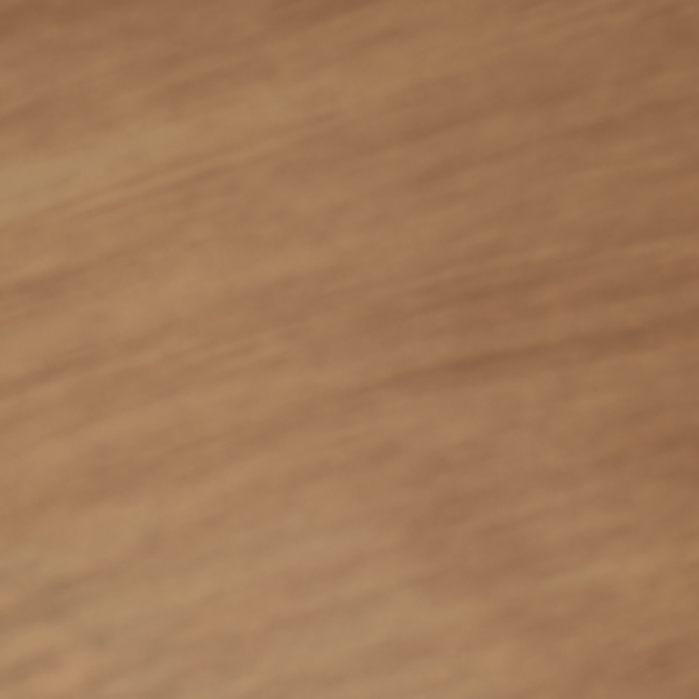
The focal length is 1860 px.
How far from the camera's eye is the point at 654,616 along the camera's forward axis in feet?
0.652

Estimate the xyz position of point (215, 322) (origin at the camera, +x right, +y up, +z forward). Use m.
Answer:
(-0.014, 0.003, 0.191)

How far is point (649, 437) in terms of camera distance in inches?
7.68

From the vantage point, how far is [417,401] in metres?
0.193

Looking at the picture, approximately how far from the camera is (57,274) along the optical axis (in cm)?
18.9

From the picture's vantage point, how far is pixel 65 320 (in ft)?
0.624

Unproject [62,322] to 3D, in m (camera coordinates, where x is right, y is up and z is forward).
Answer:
(-0.029, 0.003, 0.190)

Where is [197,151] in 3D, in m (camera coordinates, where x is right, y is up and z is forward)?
(-0.015, 0.020, 0.187)

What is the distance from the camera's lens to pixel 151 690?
7.80 inches

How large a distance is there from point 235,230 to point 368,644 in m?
0.046

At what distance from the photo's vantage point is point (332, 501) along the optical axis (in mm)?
195

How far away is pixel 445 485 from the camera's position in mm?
195

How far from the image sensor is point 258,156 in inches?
7.39
